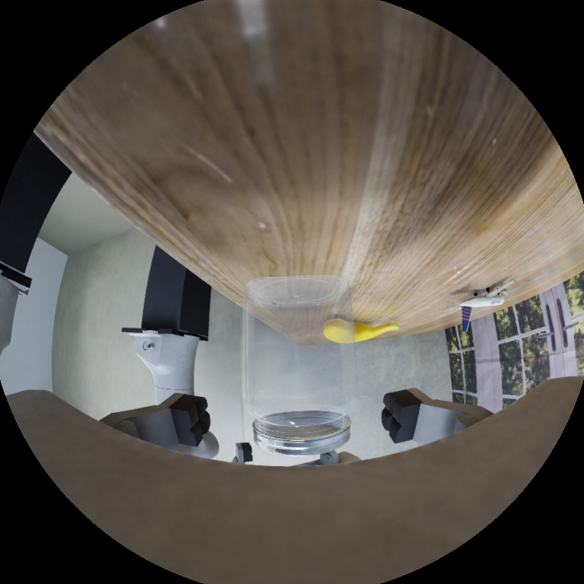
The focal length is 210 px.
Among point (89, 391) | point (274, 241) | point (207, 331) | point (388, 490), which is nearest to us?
point (388, 490)

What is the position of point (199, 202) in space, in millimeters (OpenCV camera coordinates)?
(-37, -36, 74)

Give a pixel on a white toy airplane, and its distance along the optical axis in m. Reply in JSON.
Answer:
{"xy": [468, 304], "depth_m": 0.197}

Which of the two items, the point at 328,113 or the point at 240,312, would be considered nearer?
the point at 328,113

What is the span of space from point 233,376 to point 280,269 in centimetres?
93.7

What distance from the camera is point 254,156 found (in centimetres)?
5.6

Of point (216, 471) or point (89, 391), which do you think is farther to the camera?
point (89, 391)

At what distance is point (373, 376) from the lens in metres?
0.871

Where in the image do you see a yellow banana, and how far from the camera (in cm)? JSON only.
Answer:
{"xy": [362, 328], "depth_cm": 36.3}

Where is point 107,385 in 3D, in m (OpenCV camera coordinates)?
(-1.285, 0.654, 0.958)

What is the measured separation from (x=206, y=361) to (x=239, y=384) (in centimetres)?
20.9

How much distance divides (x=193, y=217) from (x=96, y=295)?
186.9 cm

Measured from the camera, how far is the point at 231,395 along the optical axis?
906 mm

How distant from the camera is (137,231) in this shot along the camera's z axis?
128.2 cm

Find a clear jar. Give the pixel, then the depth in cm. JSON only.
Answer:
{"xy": [294, 311], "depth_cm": 14.2}

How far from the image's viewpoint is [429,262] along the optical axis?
0.440ft

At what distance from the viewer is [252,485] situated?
2.4 cm

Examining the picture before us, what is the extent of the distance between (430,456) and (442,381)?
1.166 meters

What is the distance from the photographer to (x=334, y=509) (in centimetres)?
1.8

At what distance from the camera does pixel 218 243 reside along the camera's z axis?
0.347ft
